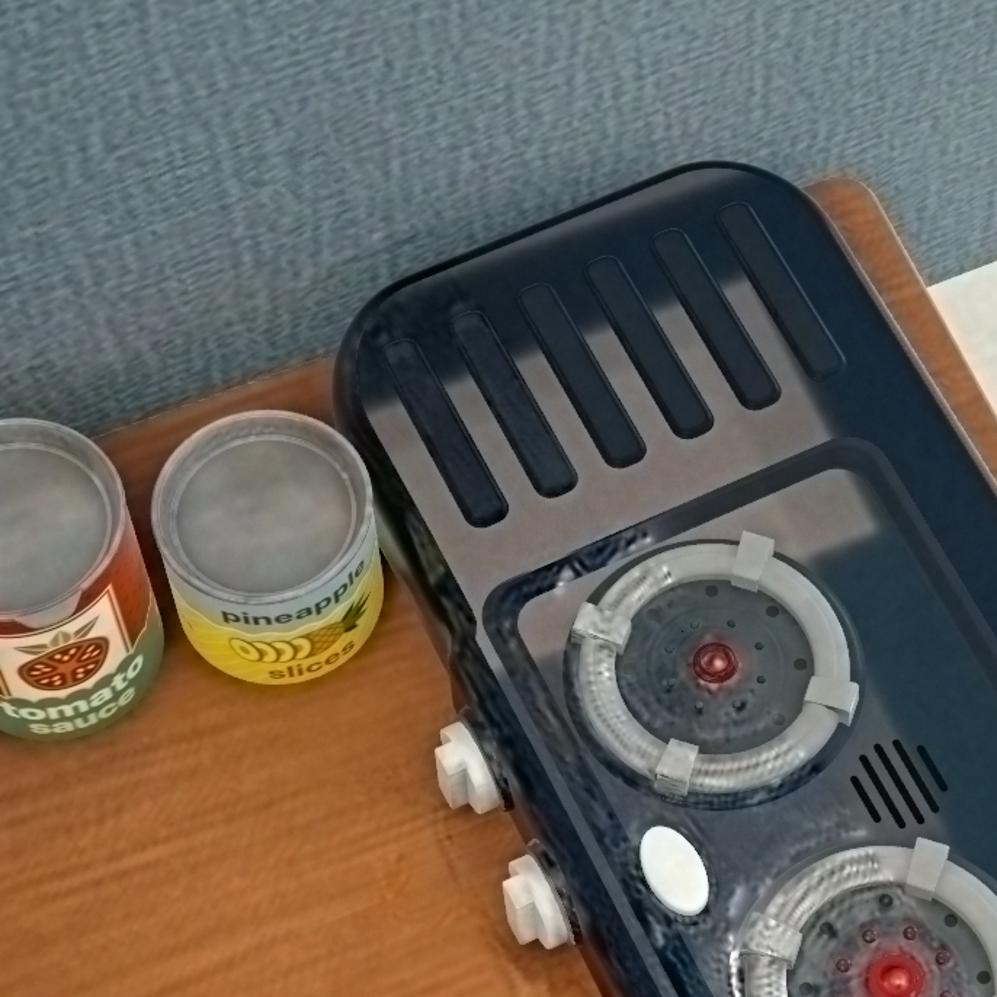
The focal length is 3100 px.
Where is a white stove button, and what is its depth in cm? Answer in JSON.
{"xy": [682, 868], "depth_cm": 89.7}
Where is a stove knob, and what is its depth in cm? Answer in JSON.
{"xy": [525, 895], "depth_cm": 90.6}
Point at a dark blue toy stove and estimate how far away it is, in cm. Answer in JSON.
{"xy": [951, 837], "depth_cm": 90.8}
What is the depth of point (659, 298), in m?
0.984
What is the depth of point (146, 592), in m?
0.938
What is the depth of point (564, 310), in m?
0.979
